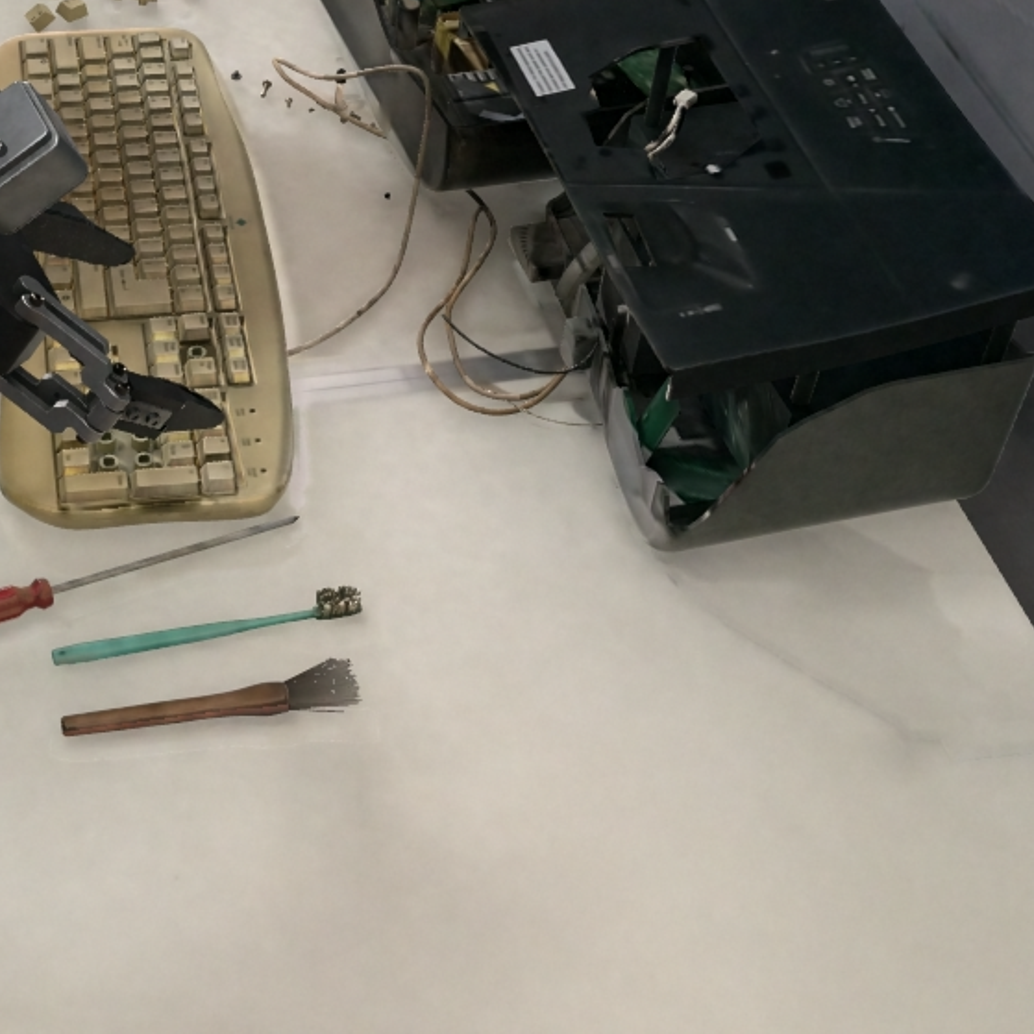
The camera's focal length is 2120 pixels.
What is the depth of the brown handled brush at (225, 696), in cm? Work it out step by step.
Actual size ≈ 14.8 cm
Opposite edges: (61, 717), (354, 680)
Size in pixels = √((354 - 61)² + (717 - 680)²) = 295 px
Depth = focal length · actual size / size in pixels = 2120 · 14.8 / 295 = 106.4 cm
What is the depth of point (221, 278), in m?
1.26
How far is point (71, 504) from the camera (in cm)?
113.1
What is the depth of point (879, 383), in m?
1.12
